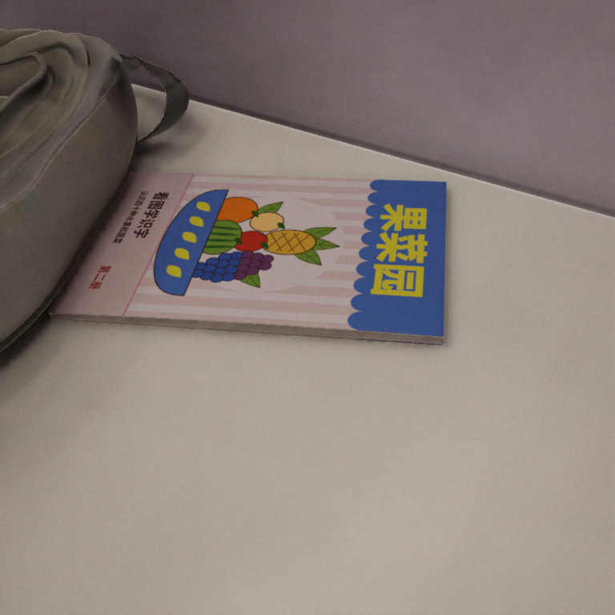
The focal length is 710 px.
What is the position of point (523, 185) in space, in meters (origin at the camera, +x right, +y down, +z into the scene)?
(0.135, -0.076, 0.442)

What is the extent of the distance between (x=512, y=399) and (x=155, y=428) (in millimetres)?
163

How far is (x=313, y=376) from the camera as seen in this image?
13.34 inches

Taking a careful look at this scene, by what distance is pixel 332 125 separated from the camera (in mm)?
498

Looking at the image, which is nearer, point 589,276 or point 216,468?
point 216,468

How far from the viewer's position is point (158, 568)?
272 millimetres

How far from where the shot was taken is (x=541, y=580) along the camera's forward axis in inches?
10.23

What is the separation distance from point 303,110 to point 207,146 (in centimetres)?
7.4

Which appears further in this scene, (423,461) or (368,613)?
(423,461)

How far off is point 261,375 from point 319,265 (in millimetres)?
79

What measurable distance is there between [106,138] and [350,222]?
154mm

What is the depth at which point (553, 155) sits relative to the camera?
418 millimetres

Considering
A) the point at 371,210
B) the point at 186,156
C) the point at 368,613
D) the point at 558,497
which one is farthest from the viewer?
the point at 186,156

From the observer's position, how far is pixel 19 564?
0.28 metres

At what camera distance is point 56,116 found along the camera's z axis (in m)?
0.42

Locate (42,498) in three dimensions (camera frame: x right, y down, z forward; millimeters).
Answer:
(-112, 81, 298)

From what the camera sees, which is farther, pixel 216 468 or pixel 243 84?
pixel 243 84

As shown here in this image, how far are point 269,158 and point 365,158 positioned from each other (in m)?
0.07

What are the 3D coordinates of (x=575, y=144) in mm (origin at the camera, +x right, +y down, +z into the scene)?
(154, -94, 406)

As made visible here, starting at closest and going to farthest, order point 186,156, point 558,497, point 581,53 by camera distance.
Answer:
point 558,497 → point 581,53 → point 186,156

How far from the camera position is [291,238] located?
1.344 ft

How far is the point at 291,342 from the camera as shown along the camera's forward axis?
35.7 centimetres

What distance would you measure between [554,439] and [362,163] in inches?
9.42
